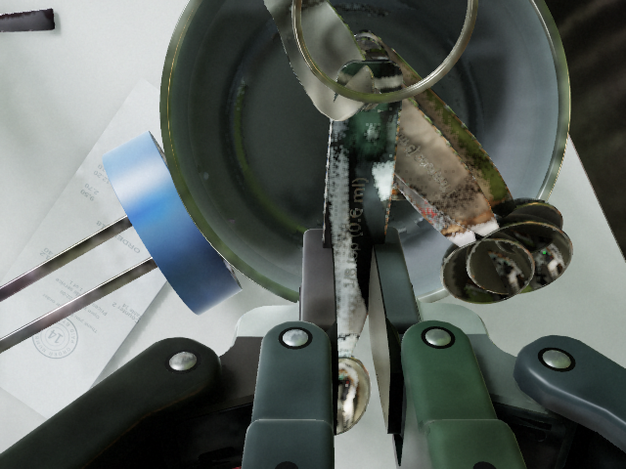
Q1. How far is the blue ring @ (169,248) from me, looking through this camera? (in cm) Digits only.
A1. 26.2

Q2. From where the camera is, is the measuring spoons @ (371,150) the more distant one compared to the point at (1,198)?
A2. no

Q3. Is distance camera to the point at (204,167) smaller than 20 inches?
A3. yes

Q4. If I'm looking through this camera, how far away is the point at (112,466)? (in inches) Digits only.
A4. 3.4

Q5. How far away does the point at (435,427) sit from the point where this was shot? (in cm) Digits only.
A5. 8.2

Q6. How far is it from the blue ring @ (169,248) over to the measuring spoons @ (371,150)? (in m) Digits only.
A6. 0.163

